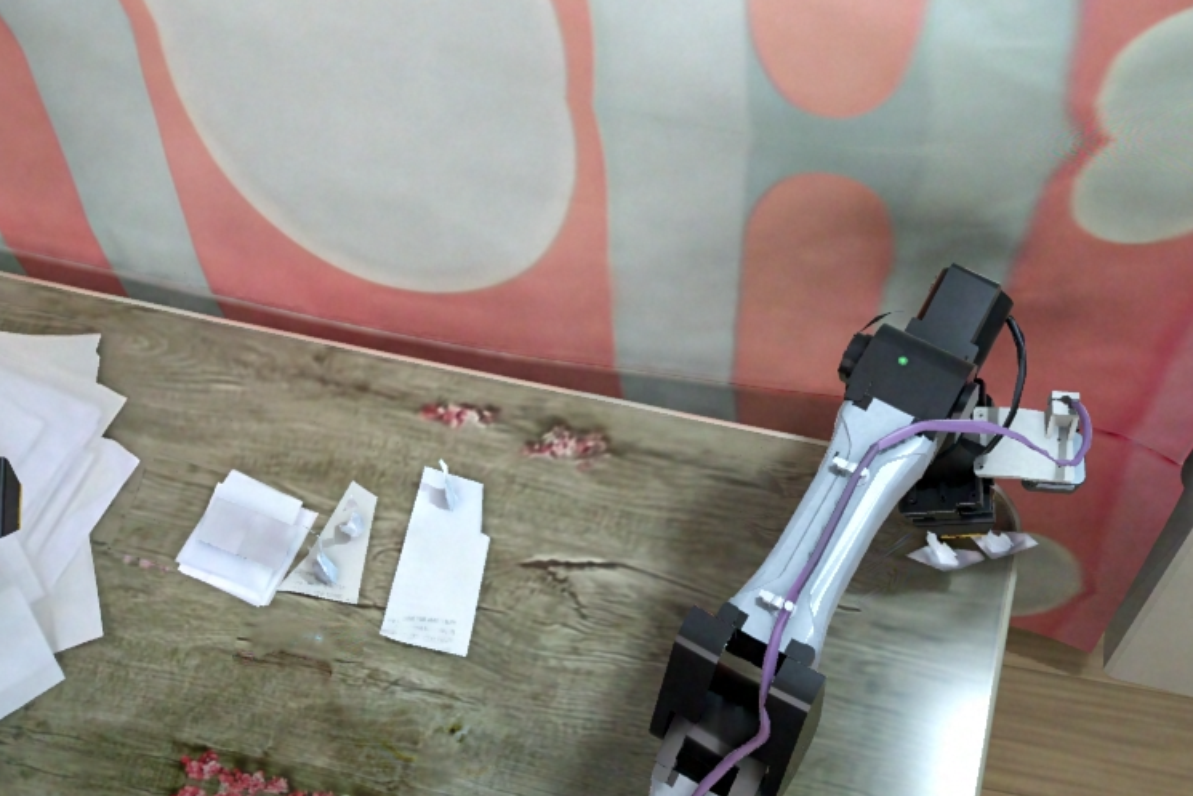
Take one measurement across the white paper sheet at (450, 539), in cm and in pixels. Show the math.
True size ≈ 14.8 cm
Edges: (422, 646), (467, 479)
Size in the image = √((467 − 422)² + (646 − 479)²) = 173 px
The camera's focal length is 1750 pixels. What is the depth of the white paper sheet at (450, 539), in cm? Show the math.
Depth = focal length × true size / size in the image = 1750 × 14.8 / 173 = 149.7 cm
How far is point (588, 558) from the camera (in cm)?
146.2
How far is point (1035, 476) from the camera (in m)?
1.252
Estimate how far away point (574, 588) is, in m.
1.451
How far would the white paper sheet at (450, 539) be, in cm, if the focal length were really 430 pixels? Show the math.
Depth = focal length × true size / size in the image = 430 × 14.8 / 173 = 36.8 cm
